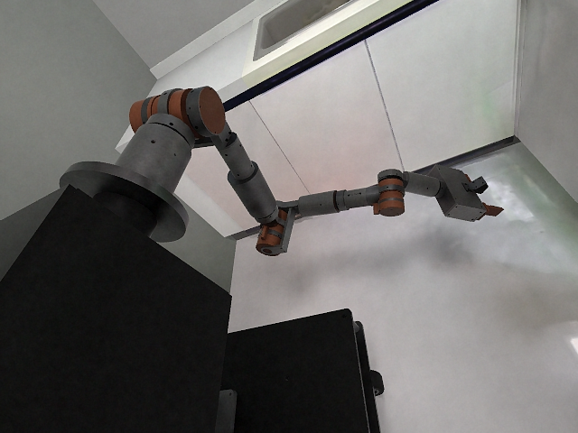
Estimate the camera's range to the cabinet door at pixel (472, 67).
Relative to the camera, the cabinet door at pixel (472, 67) sits at a depth of 940 millimeters.
How big is the depth gap between the spot at (211, 190) and the spot at (125, 354)?
From the viewpoint, the spot at (211, 190) is farther than the spot at (125, 354) by approximately 1034 millimeters.
Identify whichever of the spot at (371, 149) and the spot at (204, 96) lies farther from the camera.
Between the spot at (371, 149) and the spot at (204, 96), the more distant from the lens is the spot at (371, 149).
